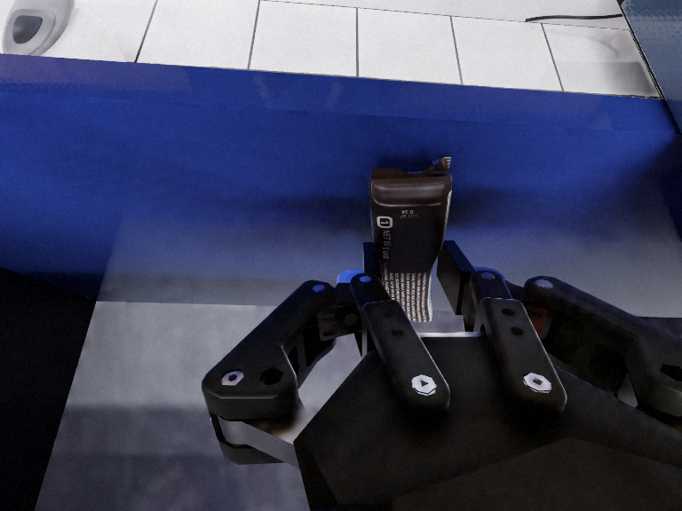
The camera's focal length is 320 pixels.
[request] Does the gap between the lens and the dark brown bar located at (409, 254) exceed 100 mm?
A) Yes B) No
[reply] A
[request] Is the spot at pixel (402, 269) more remote from the camera than the spot at pixel (394, 426)?
A) No B) Yes
[reply] B
[request] The spot at pixel (131, 208) — depth?
A) 848 mm B) 396 mm C) 86 mm D) 184 mm
[reply] D
[request] Which sits closer to the camera, the spot at pixel (431, 330) or the spot at pixel (339, 488), in this frame?
A) the spot at pixel (431, 330) B) the spot at pixel (339, 488)
[reply] B
[request] Estimate how far from the lens the spot at pixel (385, 160) is.
A) 92 mm B) 141 mm C) 215 mm
[reply] B
[request] Compute the depth of the spot at pixel (610, 437) in camera coordinates.
A) 67 mm B) 32 mm
[reply] A
[request] dist the dark brown bar located at (409, 254) to the spot at pixel (339, 488)?
A) 109 mm B) 52 mm
[reply] A
[request] Find the real distance, not the image one, between the spot at pixel (431, 330) and the spot at pixel (385, 160).
A) 151 mm B) 328 mm C) 223 mm
[reply] B
